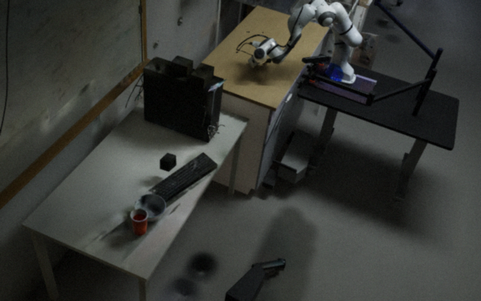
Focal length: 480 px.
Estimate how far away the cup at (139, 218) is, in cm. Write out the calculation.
Real span ≈ 14.4 cm
Endpoints: (139, 208), (139, 235)
Span in pixels = 235 − 208 = 27 px
Depth = focal length × real span ÷ span in pixels = 480 × 14.4 ÷ 27 = 256.0 cm
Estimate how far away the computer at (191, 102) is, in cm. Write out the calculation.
Real span ≈ 48.9 cm
Endpoints: (143, 87), (219, 111)
Span in pixels = √((219 − 143)² + (111 − 87)²) = 80 px
Depth = focal length × real span ÷ span in pixels = 480 × 48.9 ÷ 80 = 293.4 cm
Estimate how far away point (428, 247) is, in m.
3.577
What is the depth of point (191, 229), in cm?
344.7
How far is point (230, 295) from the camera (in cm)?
295.0
